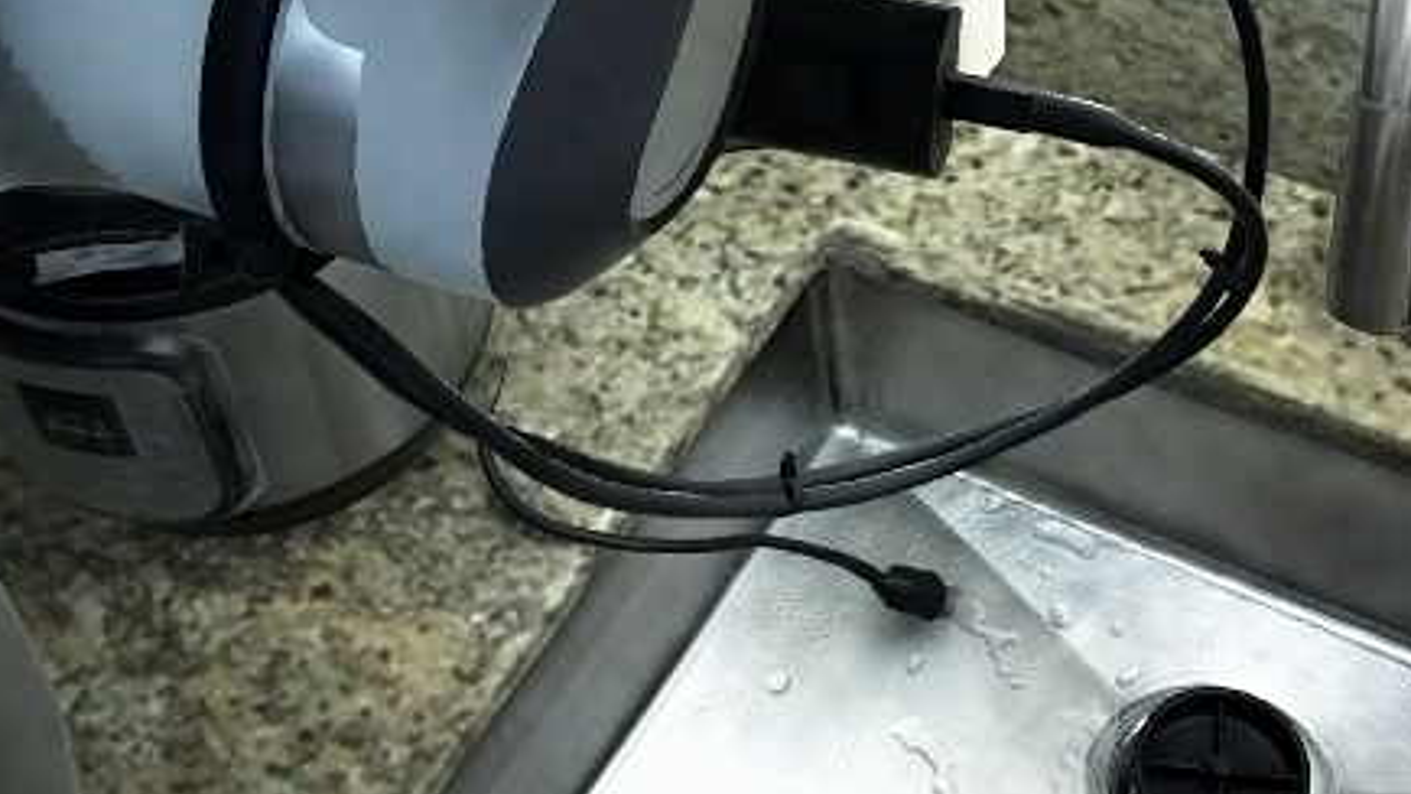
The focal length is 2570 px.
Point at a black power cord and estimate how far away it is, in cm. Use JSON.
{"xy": [931, 590], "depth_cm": 127.4}
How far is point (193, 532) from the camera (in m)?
1.158
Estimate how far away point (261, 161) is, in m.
0.510
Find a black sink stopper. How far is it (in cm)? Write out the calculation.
Pixel: (1224, 753)
Endpoints: (1134, 766), (1309, 766)
Size in the image = 1309 − 1134 = 175 px
Real size ≈ 8.1 cm
Distance from the camera = focal length × real size ÷ size in the image = 2570 × 8.1 ÷ 175 = 119.0 cm
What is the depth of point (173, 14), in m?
0.506
